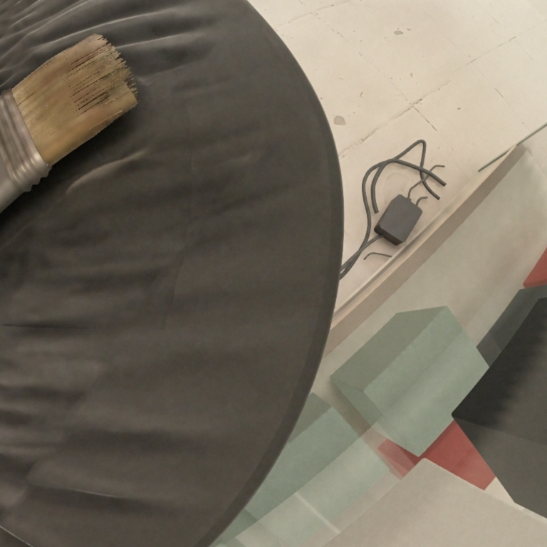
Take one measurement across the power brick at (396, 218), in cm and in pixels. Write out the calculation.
Actual size ≈ 5.6 cm
Edges: (384, 211), (413, 229)
Apparent size = √((413 - 384)² + (229 - 211)²) = 34 px
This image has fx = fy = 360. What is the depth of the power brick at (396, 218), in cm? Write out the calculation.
Distance = focal length · actual size / apparent size = 360 · 5.6 / 34 = 59.3 cm
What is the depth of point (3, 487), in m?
0.07
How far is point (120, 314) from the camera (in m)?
0.09
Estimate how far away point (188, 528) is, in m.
0.08
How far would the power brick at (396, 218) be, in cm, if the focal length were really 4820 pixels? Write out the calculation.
Distance = focal length · actual size / apparent size = 4820 · 5.6 / 34 = 793.9 cm
